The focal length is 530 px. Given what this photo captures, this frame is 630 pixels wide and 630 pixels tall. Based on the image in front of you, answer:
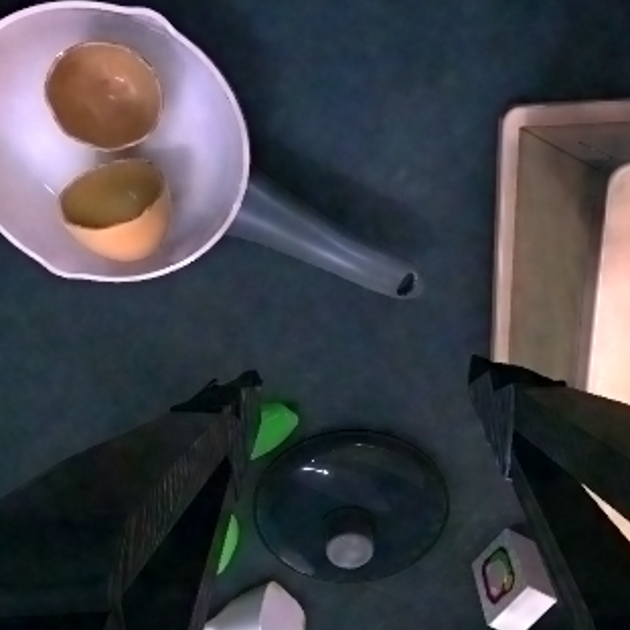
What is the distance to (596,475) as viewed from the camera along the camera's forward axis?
8.7 cm

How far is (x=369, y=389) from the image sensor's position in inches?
12.05

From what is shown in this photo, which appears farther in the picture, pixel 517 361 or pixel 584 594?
pixel 517 361

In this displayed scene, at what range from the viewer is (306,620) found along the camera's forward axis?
1.312ft

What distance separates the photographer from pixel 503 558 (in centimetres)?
34.6

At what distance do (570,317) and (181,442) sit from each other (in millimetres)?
148

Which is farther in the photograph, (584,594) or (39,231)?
(39,231)

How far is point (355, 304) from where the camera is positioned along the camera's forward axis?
0.28 meters

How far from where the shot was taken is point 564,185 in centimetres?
17.9

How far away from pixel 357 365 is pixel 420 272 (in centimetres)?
7.9

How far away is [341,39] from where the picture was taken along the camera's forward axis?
21.3 cm

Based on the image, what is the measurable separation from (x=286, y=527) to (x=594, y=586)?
0.26 m

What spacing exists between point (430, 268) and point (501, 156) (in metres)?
0.07

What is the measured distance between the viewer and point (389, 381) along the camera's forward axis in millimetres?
303

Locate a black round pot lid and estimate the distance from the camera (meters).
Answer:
(335,519), 0.330 meters

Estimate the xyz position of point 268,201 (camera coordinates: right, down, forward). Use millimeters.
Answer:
(-19, -51, 225)

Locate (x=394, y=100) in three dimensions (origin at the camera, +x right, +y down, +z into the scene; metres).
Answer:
(0.037, -0.100, 0.226)
